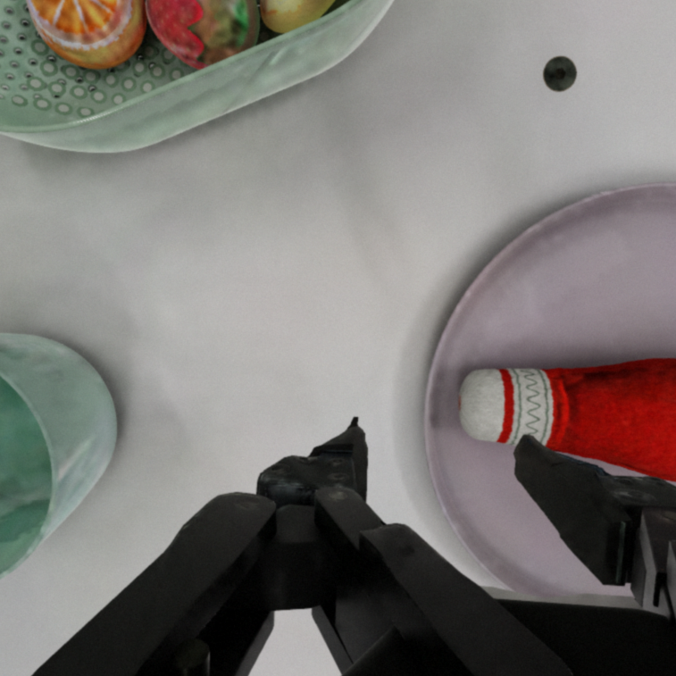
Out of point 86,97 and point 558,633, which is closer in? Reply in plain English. That's point 558,633.
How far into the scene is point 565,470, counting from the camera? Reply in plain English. Roughly 145 millimetres from the viewpoint.
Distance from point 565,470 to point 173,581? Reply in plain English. My estimate is 120 millimetres.
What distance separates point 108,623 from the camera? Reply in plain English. Looks like 63 millimetres.
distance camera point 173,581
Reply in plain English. Roughly 72 millimetres from the viewpoint.
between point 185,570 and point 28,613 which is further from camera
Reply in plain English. Looks like point 28,613.
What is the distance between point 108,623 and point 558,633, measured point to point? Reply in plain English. About 63 millimetres apart.
